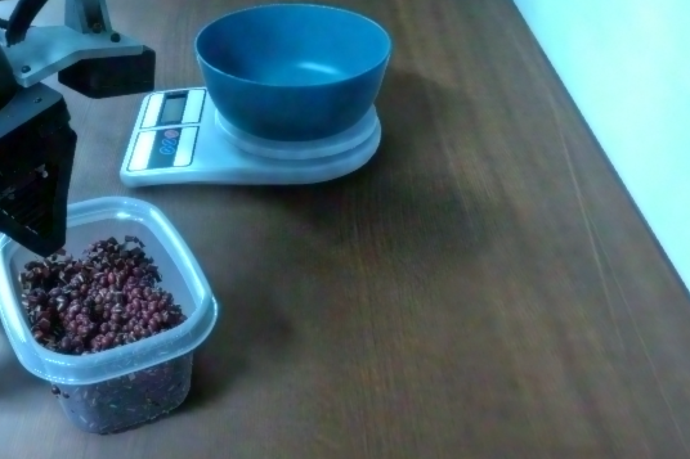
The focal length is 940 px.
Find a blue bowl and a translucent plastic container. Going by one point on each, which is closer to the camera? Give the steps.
Blue bowl: pixel (255, 76), depth ≈ 87.5 cm
Translucent plastic container: pixel (89, 382), depth ≈ 51.2 cm
Depths: 51.2 < 87.5
Closer to the camera: translucent plastic container
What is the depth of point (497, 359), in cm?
62.1
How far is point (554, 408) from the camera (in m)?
0.584
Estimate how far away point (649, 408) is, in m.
0.584
